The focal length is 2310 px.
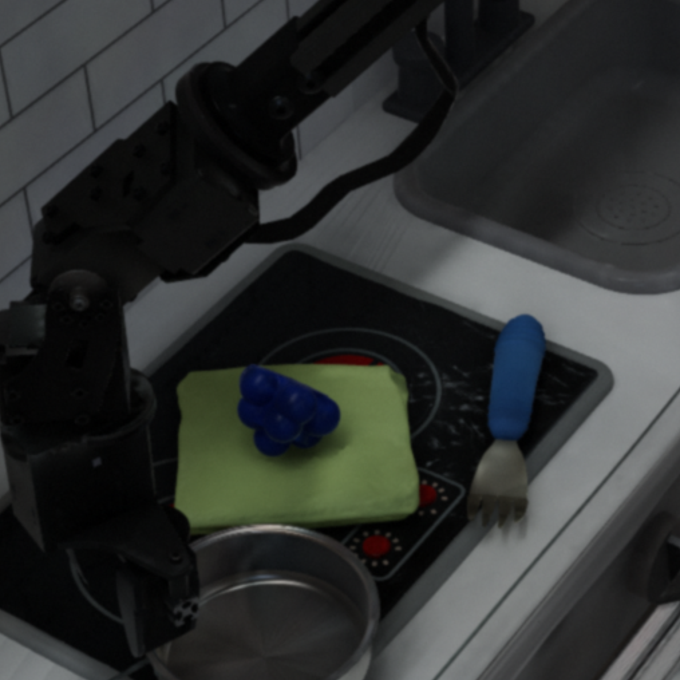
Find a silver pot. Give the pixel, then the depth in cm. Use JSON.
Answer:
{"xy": [220, 673], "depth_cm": 94.2}

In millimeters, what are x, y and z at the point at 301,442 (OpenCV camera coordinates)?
(-17, 45, 1014)

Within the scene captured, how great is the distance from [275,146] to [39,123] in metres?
0.296

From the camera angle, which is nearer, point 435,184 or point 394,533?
point 394,533

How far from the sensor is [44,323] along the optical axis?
77.4cm

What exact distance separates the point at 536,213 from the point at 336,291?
0.574 feet

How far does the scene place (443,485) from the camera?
40.14 inches

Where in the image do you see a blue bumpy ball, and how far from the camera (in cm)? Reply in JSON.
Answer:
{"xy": [261, 406], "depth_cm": 101.0}

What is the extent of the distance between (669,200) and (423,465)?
0.981ft

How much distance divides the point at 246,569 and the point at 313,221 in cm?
23.4

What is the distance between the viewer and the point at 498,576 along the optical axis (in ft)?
3.222

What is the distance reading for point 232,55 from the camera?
112.6 centimetres

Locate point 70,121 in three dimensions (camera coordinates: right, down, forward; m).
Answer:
(-0.121, -0.098, 1.036)

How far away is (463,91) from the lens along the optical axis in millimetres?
1253

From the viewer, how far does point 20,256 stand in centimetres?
104.1

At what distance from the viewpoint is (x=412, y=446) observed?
1039mm

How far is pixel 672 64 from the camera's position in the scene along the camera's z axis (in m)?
1.322

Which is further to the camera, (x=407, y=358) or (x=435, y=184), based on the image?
(x=435, y=184)

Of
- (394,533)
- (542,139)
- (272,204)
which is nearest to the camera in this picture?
(394,533)
